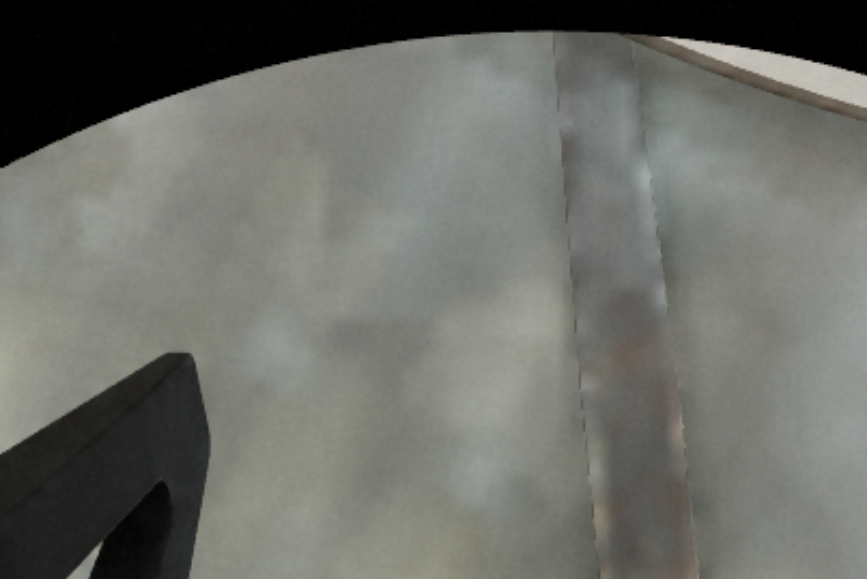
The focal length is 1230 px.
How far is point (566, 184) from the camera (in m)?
0.195
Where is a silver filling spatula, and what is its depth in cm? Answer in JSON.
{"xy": [607, 267], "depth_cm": 19.7}
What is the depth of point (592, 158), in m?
0.195
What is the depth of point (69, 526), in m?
0.102
